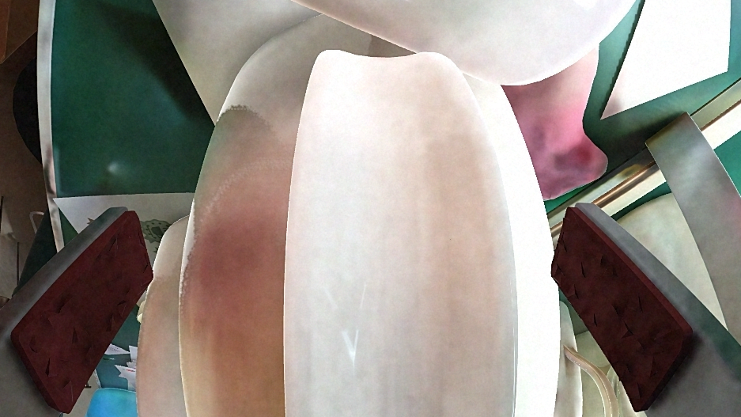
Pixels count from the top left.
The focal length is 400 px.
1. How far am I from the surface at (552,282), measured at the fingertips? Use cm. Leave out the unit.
7
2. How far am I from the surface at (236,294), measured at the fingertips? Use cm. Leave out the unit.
3
